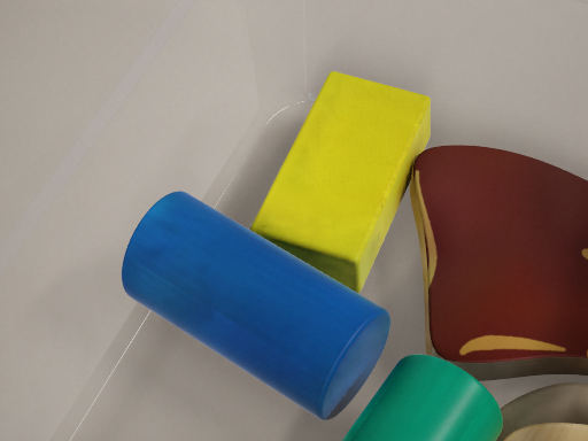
If I drew a straight line from the blue cylinder at (163, 263) to the spot at (544, 278), how long would it be?
A. 9 cm
B. 30 cm
C. 53 cm
D. 17 cm
A
If I drew a straight line from the spot at (201, 216) to the spot at (548, 226), how long would it be?
A. 26 cm
B. 9 cm
C. 13 cm
D. 18 cm
B
If I drew a straight line from the spot at (481, 261) to the spot at (169, 292), how long would it be?
A. 12 cm
B. 5 cm
C. 8 cm
D. 4 cm
C
If I drew a straight line from the spot at (463, 209) to the spot at (337, 231), how long would it be?
A. 1 cm
B. 7 cm
C. 2 cm
D. 4 cm
D
For this image, is the blue cylinder at (163, 263) less than 16 cm away from the camera?
A. No
B. Yes
A
Where along the depth axis is the spot at (548, 226), counting from the camera?
A. 53 cm
B. 35 cm
B
